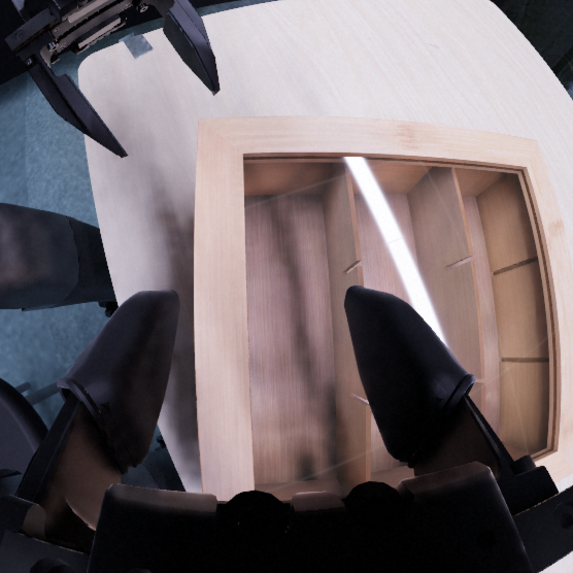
Input: Distance of the point at (79, 215) from the lens? No need to be exact.
Output: Around 85 centimeters.
Input: What is the distance between the camera and the point at (235, 465)? No need to be exact.
Output: Around 14 centimeters.
Input: From where the camera stands, is the point at (221, 176) or the point at (155, 114) closer?
Output: The point at (221, 176).
Input: what depth is the point at (150, 214) at
No need to be exact.
Output: Around 24 centimeters.
Input: Next, the distance between the point at (155, 114) and the point at (119, 560). No need to be exact.
Output: Around 31 centimeters.
